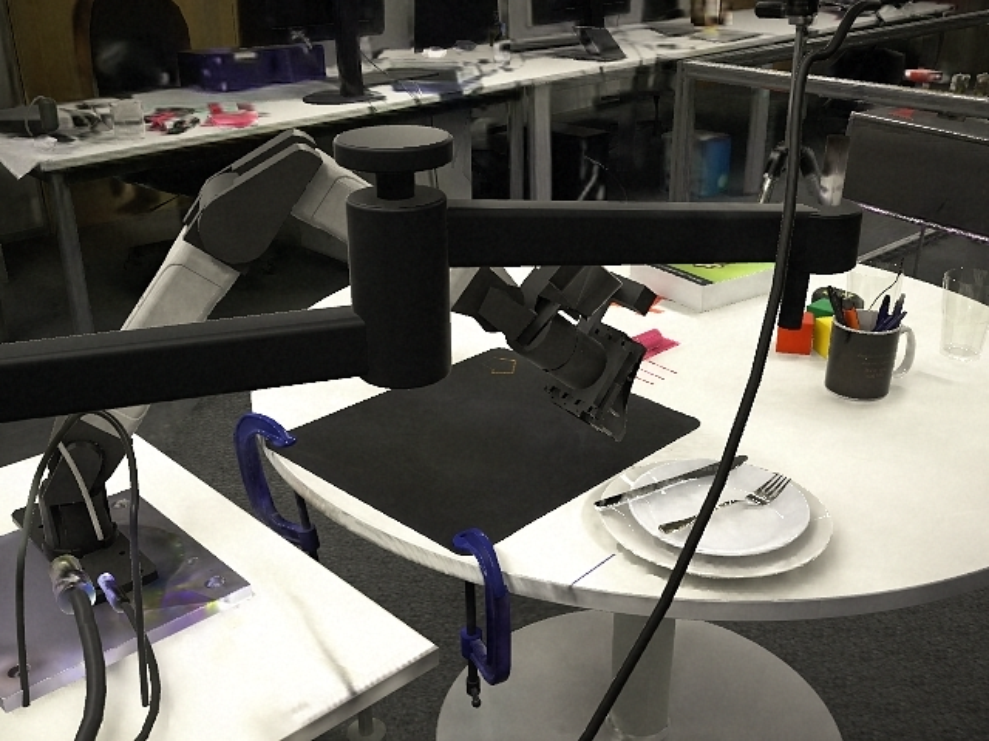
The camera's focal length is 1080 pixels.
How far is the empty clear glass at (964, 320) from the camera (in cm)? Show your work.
True size ≈ 13.6 cm
Endpoints: (963, 361), (966, 268)
Size in the image = √((966 − 963)² + (361 − 268)²) = 93 px
Depth = focal length × true size ÷ size in the image = 1080 × 13.6 ÷ 93 = 157.9 cm
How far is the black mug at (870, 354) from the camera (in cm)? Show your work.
True size ≈ 13.0 cm
Endpoints: (864, 401), (877, 310)
Size in the image = √((877 − 864)² + (401 − 310)²) = 92 px
Depth = focal length × true size ÷ size in the image = 1080 × 13.0 ÷ 92 = 152.6 cm
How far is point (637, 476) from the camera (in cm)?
122.8
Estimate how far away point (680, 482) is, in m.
1.187
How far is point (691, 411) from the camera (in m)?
1.429
